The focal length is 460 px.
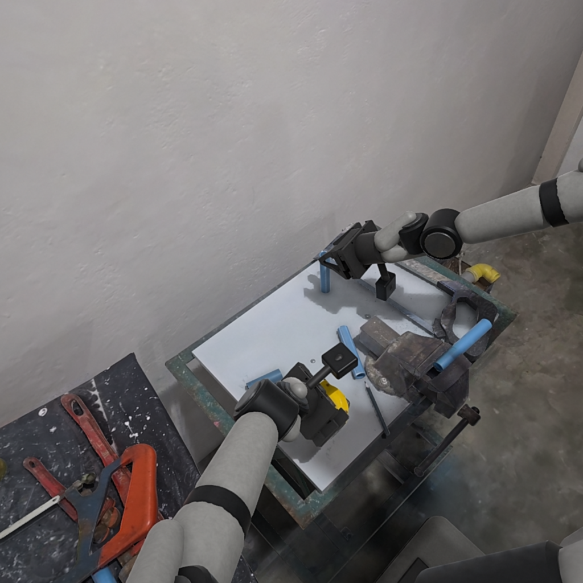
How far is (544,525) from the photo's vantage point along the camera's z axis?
54.70 inches

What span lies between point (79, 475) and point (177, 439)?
0.144 metres

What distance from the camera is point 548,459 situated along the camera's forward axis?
1.511 m

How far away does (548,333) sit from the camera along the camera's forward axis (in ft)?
5.964

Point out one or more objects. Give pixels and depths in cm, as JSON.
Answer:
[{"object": "brown bench vise", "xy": [393, 361], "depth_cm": 81.5}, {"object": "large red pipe wrench", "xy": [100, 442], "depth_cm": 68.3}, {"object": "blue pipe", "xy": [458, 347], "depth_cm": 77.7}, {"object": "black handled hacksaw", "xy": [460, 289], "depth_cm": 98.3}, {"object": "orange handled hacksaw", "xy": [144, 464], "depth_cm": 63.1}]

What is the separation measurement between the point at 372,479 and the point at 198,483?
1207 mm

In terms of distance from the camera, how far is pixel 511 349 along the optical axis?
178.3 centimetres

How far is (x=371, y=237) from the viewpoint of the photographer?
80.7 centimetres

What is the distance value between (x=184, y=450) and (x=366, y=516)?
978mm

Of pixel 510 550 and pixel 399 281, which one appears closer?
pixel 510 550

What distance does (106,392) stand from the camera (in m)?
0.748

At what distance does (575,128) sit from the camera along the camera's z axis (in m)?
2.136

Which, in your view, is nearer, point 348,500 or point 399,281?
point 399,281

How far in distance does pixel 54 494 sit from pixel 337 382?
495 mm

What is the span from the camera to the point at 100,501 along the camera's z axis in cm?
60.7

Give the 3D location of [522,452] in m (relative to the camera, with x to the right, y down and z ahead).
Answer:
(0.761, 0.530, 1.532)

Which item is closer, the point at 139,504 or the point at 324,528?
the point at 139,504

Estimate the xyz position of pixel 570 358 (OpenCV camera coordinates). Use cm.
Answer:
(104.4, 25.1, 174.1)
